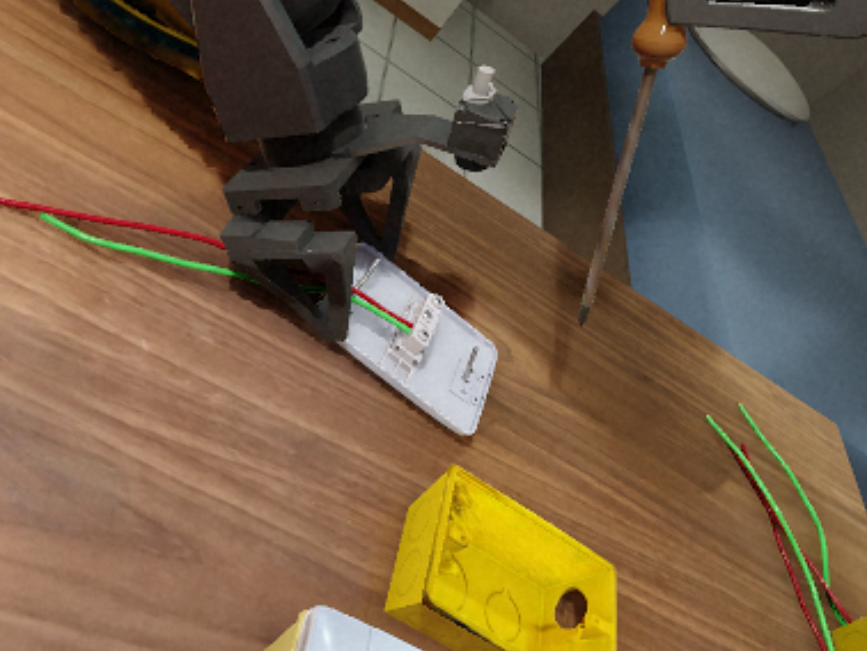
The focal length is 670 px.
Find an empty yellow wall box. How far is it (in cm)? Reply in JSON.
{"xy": [480, 601], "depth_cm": 35.6}
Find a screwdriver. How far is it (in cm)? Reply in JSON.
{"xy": [661, 40], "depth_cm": 30.3}
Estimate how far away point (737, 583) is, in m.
0.48
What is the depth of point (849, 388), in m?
1.58
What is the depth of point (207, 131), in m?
0.43
